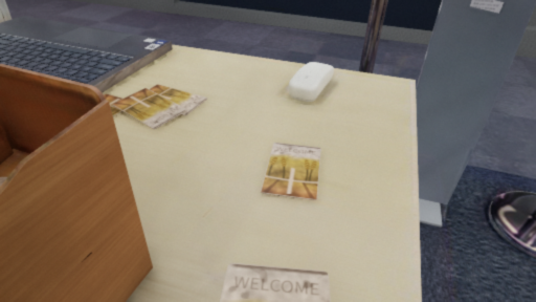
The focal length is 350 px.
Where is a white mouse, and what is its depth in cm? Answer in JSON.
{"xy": [312, 85], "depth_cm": 47.3}
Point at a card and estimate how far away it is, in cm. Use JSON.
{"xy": [183, 98], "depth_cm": 48.2}
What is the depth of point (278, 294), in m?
0.176
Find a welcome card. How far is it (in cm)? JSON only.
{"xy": [299, 181], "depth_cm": 34.8}
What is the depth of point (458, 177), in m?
1.303
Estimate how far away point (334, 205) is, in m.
0.326
